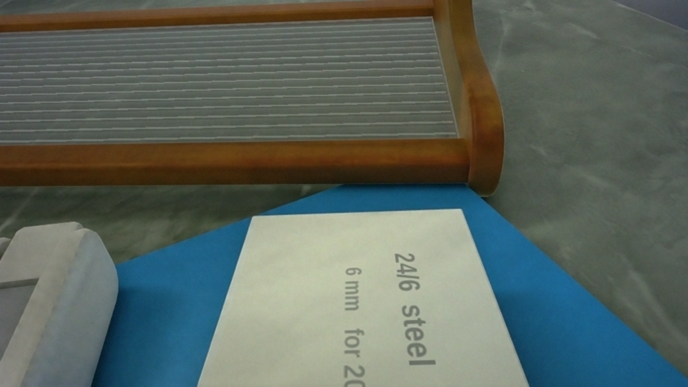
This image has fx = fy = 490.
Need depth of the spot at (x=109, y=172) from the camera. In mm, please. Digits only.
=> 194
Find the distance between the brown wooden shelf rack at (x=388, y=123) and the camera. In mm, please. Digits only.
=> 214
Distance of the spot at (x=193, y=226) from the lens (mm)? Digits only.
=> 201
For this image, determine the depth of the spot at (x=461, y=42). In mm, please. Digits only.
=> 221
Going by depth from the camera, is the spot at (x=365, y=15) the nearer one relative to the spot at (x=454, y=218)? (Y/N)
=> N.
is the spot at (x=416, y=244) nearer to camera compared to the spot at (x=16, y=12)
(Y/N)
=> Y.
